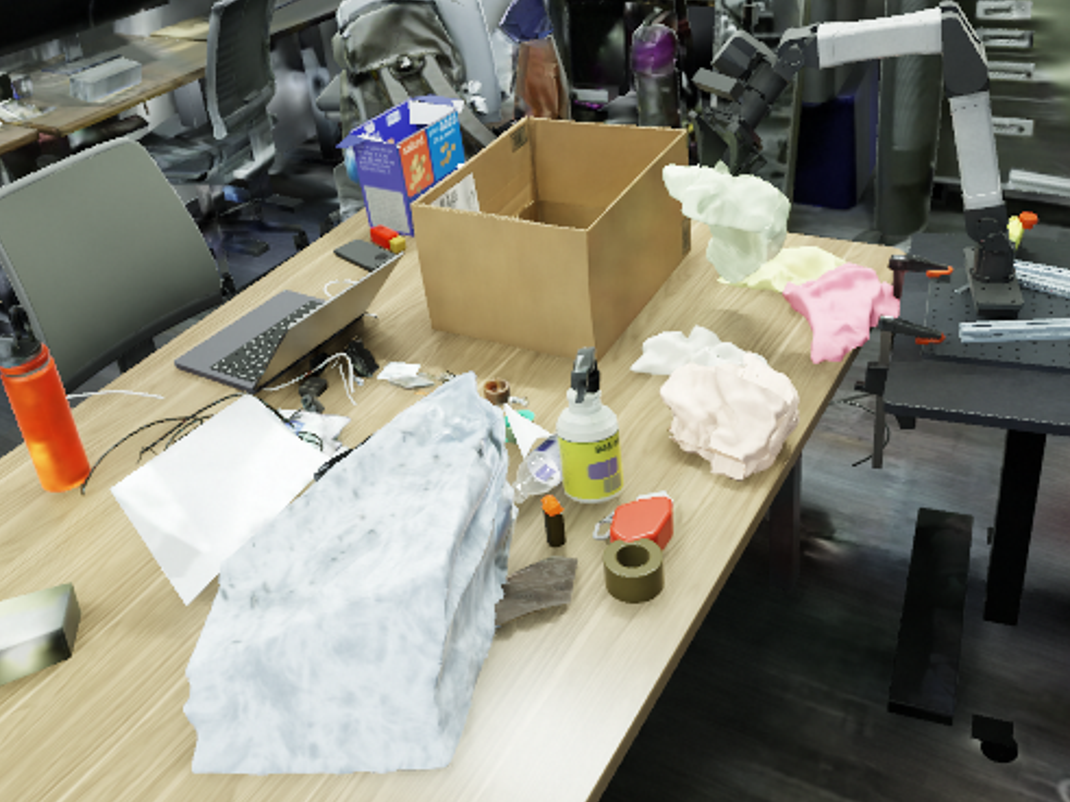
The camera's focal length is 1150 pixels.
The crumpled pale blue bag at (301, 678) has a width of 0.3 m.
Of the crumpled pale blue bag at (301, 678) and the cardboard box at (513, 238), the one farther from the camera is the cardboard box.
At full length, the crumpled pale blue bag at (301, 678) measures close to 0.5 m.
Looking through the camera, the pale green shirt at (737, 223) is about 1.8 m away.
